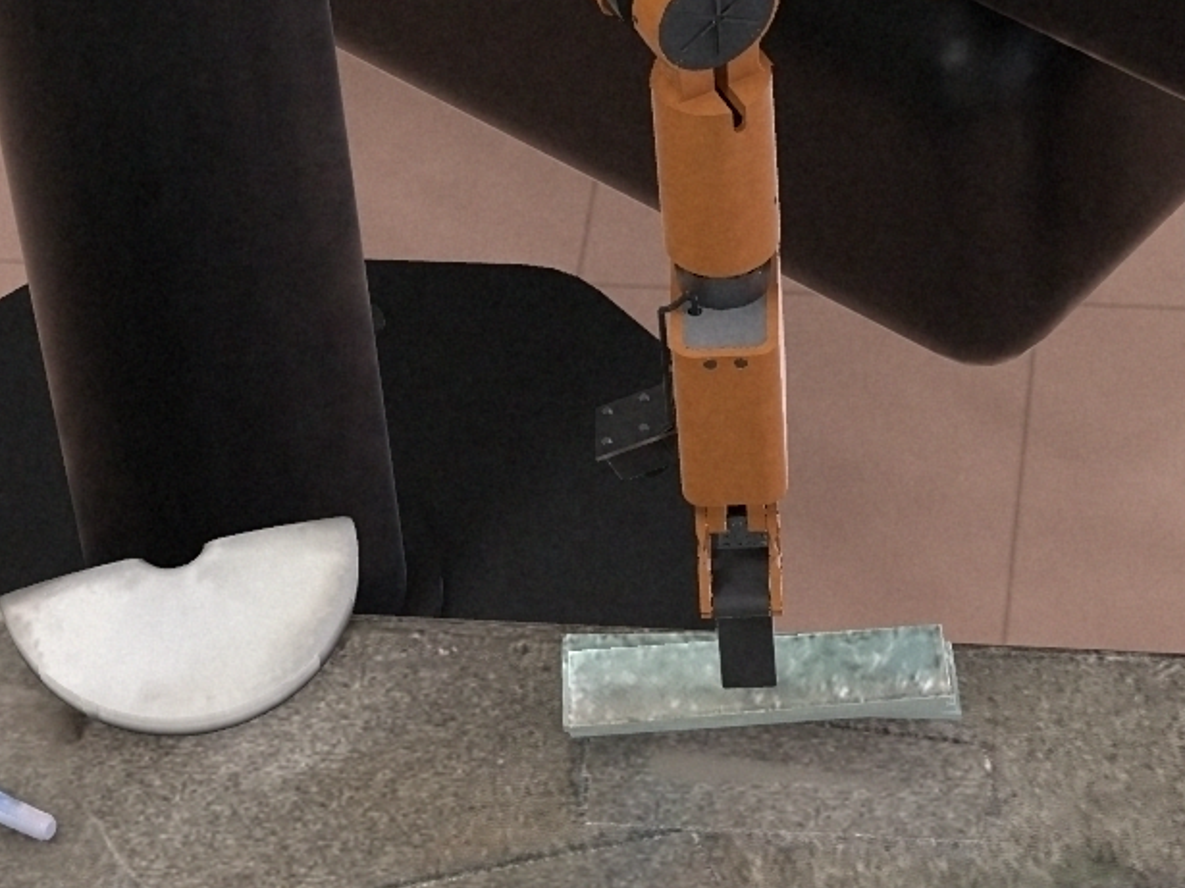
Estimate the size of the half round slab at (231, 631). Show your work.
True size ≈ 13.3 cm
Edge pixels: (37, 676), (354, 603)
Size in pixels = √((354 − 37)² + (676 − 603)²) = 325 px
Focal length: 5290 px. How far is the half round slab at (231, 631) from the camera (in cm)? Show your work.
Depth = focal length × true size ÷ size in pixels = 5290 × 13.3 ÷ 325 = 216.5 cm
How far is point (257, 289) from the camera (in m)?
2.396
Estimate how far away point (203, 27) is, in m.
2.276
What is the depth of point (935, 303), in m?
2.962
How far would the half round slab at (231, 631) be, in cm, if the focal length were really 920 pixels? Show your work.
Depth = focal length × true size ÷ size in pixels = 920 × 13.3 ÷ 325 = 37.6 cm
